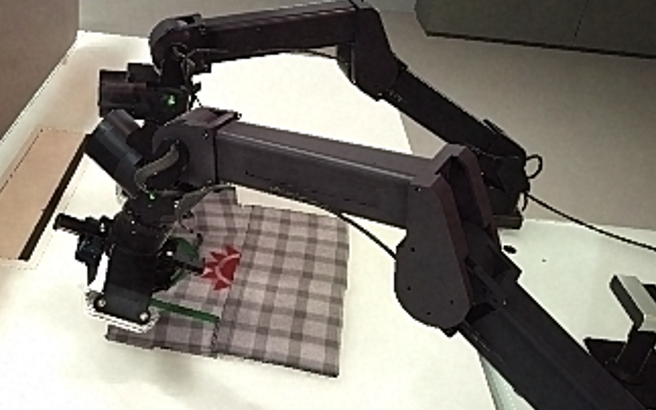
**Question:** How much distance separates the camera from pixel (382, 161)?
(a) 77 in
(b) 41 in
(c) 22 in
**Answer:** c

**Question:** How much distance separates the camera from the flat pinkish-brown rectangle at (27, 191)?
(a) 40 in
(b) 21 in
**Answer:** a

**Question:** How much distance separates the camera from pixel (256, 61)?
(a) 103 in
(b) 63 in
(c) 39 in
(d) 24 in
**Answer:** b

